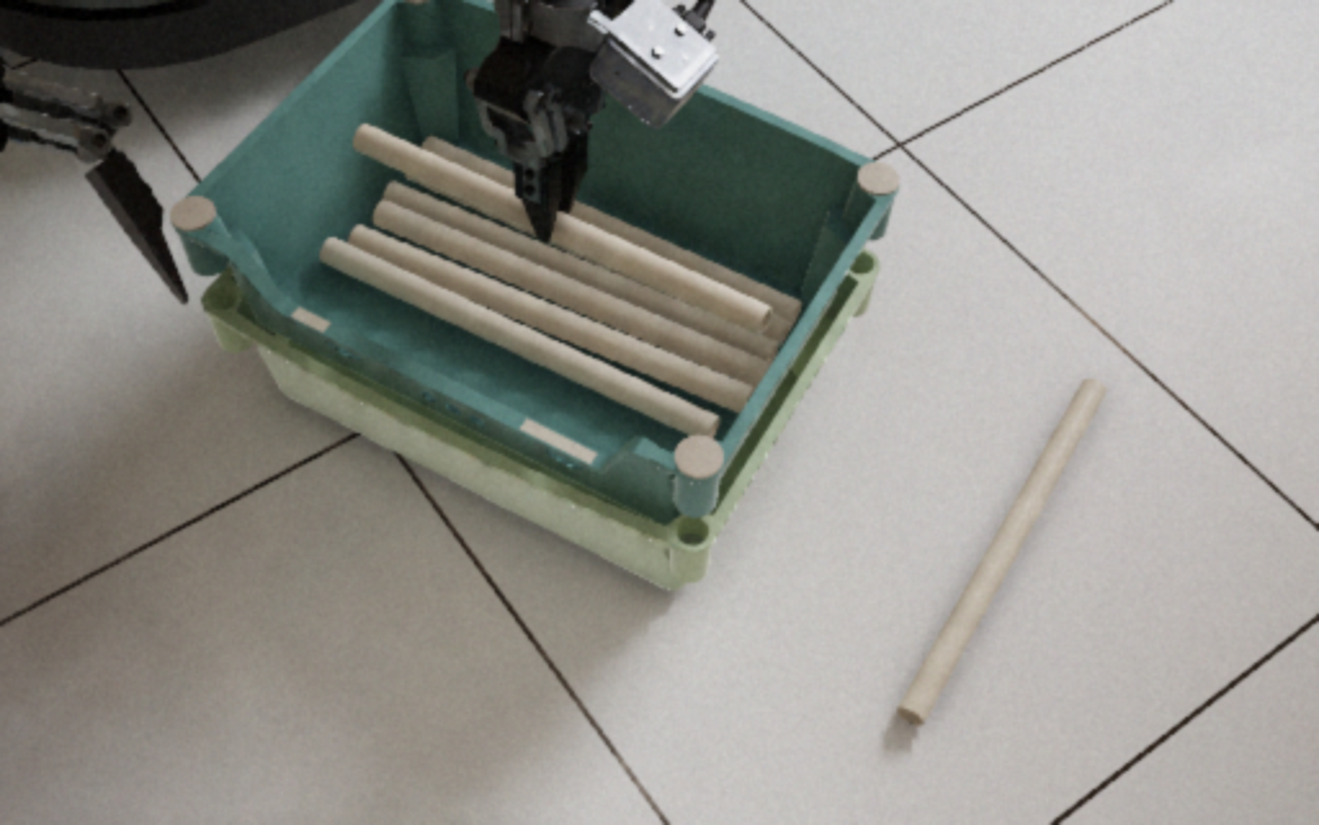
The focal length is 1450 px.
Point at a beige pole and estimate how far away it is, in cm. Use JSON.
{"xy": [738, 302], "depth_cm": 72.3}
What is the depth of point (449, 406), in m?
0.79
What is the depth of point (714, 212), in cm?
83.6
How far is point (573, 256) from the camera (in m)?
0.82
